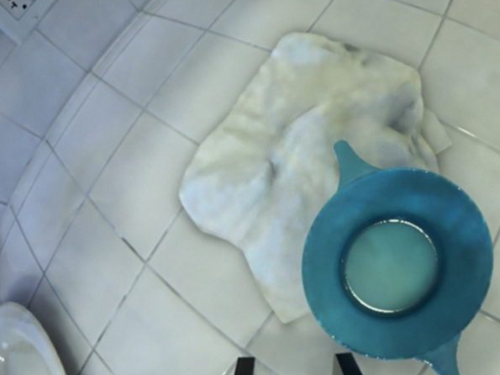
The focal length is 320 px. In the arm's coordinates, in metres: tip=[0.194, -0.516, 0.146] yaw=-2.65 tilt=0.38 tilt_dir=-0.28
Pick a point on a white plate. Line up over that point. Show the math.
White plate: pixel (28, 374)
Spot straight below the gripper: (322, 339)
Error right in the picture ~ -0.324 m
Error up in the picture ~ -0.105 m
Picture right, in the arm's axes = (cos(yaw), sin(yaw)) = (cos(-2.65), sin(-2.65)) = (-0.882, -0.472)
Picture up, in the arm's axes = (-sin(yaw), cos(yaw)) = (0.472, -0.882)
Move = error right * picture right + error up * picture up = -0.324 * (-0.882, -0.472) + (-0.105) * (0.472, -0.882) = (0.236, 0.246) m
Target = tip + move = (0.194, -0.516) + (0.236, 0.246) = (0.430, -0.270) m
Length of the move = sqrt(0.236**2 + 0.246**2) = 0.341 m
Lined up to begin with (within 0.02 m)? 0.341 >= 0.02, so no
